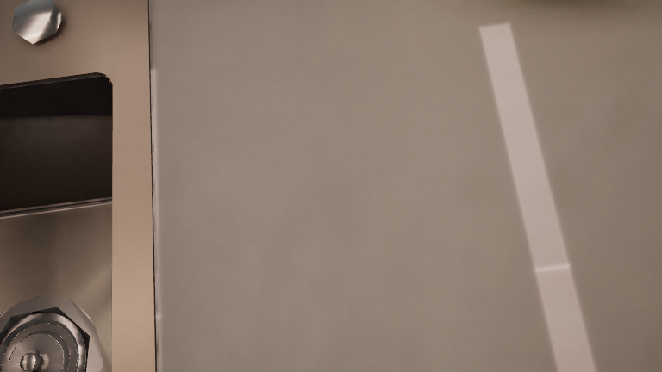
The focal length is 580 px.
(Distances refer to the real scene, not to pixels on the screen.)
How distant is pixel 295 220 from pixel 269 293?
0.040 meters

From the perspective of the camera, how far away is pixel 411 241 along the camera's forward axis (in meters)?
0.298

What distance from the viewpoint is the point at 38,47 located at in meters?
0.345

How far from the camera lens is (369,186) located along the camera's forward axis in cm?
30.8

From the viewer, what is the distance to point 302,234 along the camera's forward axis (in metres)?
0.302

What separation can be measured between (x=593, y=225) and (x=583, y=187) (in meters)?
0.021

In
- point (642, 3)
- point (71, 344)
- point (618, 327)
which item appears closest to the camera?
point (618, 327)

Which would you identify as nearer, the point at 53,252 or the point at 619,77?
the point at 619,77

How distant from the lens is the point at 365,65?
33.2 cm

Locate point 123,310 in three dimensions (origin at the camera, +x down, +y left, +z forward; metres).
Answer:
(0.063, 0.105, 0.293)

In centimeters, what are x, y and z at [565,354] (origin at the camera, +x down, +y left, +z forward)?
(8.1, -11.2, 27.7)

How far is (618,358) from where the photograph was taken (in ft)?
0.902

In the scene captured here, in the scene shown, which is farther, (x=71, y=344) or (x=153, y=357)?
(x=71, y=344)

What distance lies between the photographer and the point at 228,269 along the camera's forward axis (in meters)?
0.299

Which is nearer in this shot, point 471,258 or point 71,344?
point 471,258

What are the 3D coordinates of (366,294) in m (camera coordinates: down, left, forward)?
(0.054, -0.018, 0.291)

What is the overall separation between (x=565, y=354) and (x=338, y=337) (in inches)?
4.31

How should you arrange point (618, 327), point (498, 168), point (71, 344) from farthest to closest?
point (71, 344), point (498, 168), point (618, 327)

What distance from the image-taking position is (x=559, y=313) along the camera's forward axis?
283 millimetres

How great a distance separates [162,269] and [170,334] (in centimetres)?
3.3

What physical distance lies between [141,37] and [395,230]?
188mm

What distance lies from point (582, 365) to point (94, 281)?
1.311 feet

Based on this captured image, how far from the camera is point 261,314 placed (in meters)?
0.290
